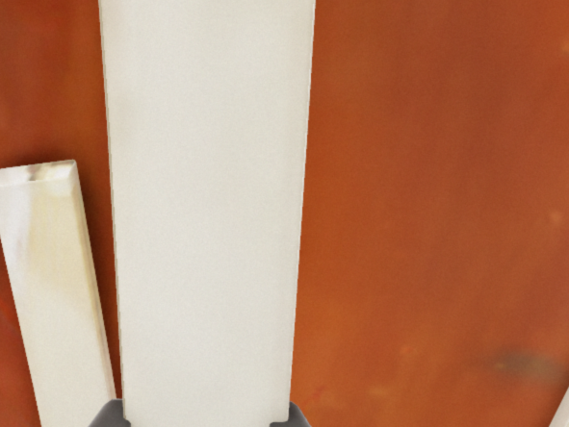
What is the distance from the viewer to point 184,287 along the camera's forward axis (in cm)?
9.0

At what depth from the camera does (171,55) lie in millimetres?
78

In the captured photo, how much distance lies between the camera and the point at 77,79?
0.158 metres

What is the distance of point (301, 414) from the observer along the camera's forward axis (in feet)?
0.334

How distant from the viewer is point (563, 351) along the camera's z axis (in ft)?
0.601

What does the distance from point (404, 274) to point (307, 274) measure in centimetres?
1.7

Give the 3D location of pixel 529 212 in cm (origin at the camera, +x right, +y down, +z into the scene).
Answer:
(4.0, 0.0, 16.7)

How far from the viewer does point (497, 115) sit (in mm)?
157

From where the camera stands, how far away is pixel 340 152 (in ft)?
0.534

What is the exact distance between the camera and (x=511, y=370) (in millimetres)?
186

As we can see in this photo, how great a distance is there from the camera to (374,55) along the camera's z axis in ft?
0.501

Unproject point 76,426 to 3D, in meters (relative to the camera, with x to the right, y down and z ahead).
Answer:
(-0.042, 0.043, 0.194)

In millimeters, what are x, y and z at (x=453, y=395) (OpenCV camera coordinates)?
(32, 35, 191)
